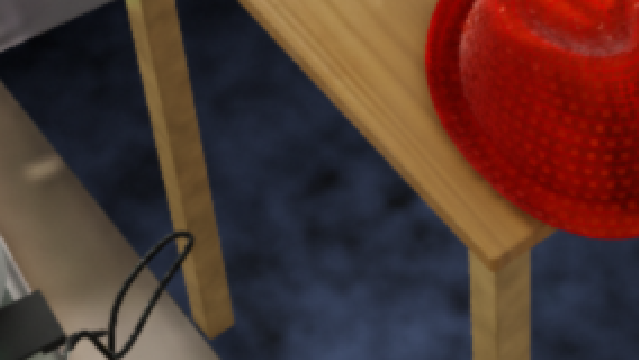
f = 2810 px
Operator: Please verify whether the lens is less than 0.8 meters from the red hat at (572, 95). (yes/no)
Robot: No.
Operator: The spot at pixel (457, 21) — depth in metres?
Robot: 2.1 meters.
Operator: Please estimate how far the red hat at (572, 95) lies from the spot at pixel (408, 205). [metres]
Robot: 1.2 meters.
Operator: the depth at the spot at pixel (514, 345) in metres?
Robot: 2.2 meters.
